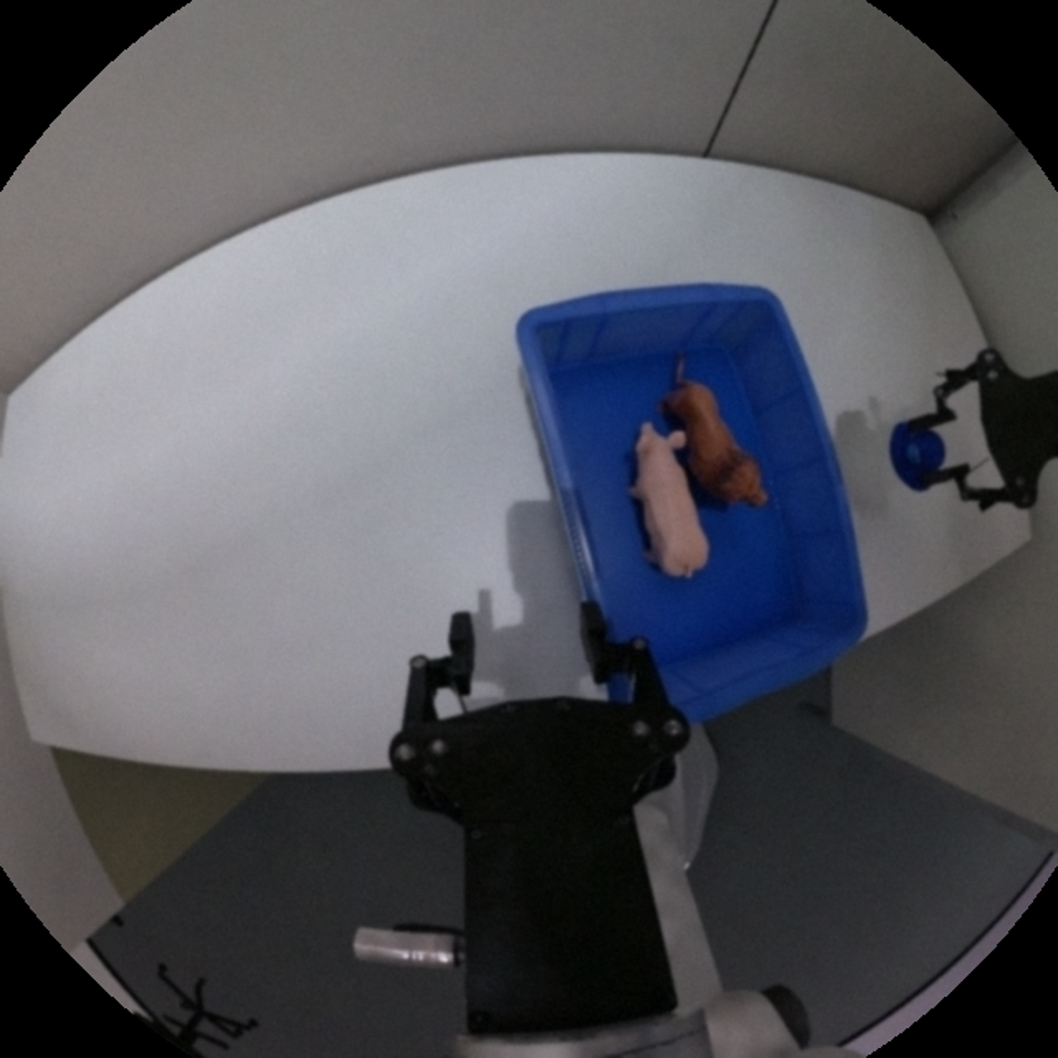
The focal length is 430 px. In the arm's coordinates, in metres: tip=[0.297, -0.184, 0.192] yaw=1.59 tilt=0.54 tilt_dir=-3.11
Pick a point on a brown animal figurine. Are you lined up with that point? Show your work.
Brown animal figurine: at (696, 409)
Going straight down, the gripper lands at: (523, 603)
Gap right in the picture ≈ 0.112 m
Gap up in the picture ≈ 0.109 m
Picture right, in the arm's axes = (cos(yaw), sin(yaw)) = (cos(1.59), sin(1.59)) = (-0.019, 1.000)
Picture up, in the arm's axes = (-sin(yaw), cos(yaw)) = (-1.000, -0.019)
Move = gap right · picture right + gap up · picture up = 0.112 · (-0.019, 1.000) + 0.109 · (-1.000, -0.019) = (-0.111, 0.110) m
New position = tip + move = (0.297, -0.184) + (-0.111, 0.110) = (0.186, -0.074) m
Distance to move = √((-0.111)² + 0.110²) = 0.156 m
Lined up (within 0.02 m)? 0.156 ≥ 0.02, so no
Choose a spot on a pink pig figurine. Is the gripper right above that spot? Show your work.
Pink pig figurine: at (671, 511)
Going straight down, the gripper lands at: (523, 603)
Gap right in the picture ≈ 0.088 m
Gap up in the picture ≈ 0.048 m
Picture right, in the arm's axes = (cos(yaw), sin(yaw)) = (cos(1.59), sin(1.59)) = (-0.019, 1.000)
Picture up, in the arm's axes = (-sin(yaw), cos(yaw)) = (-1.000, -0.019)
Move = gap right · picture right + gap up · picture up = 0.088 · (-0.019, 1.000) + 0.048 · (-1.000, -0.019) = (-0.050, 0.087) m
New position = tip + move = (0.297, -0.184) + (-0.050, 0.087) = (0.247, -0.097) m
Distance to move = √((-0.050)² + 0.087²) = 0.100 m
Lined up (within 0.02 m)? 0.100 ≥ 0.02, so no
